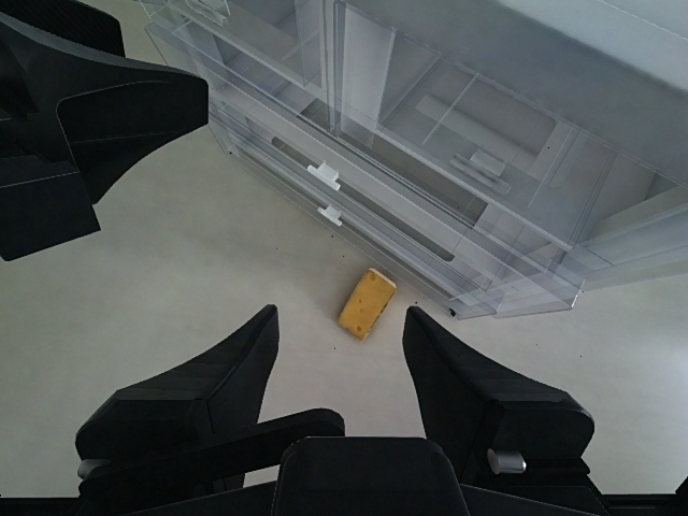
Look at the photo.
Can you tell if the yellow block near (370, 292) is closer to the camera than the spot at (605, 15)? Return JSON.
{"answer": false}
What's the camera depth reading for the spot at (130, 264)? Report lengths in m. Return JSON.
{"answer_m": 0.281}
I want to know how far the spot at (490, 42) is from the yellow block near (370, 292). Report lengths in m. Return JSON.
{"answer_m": 0.195}
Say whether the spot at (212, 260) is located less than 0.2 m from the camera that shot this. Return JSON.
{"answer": false}
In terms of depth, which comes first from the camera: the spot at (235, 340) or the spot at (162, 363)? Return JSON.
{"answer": "spot at (235, 340)"}
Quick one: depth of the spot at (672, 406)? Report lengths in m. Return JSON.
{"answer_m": 0.259}
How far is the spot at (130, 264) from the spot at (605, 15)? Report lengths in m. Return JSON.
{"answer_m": 0.377}
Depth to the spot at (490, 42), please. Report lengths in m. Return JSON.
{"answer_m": 0.080}
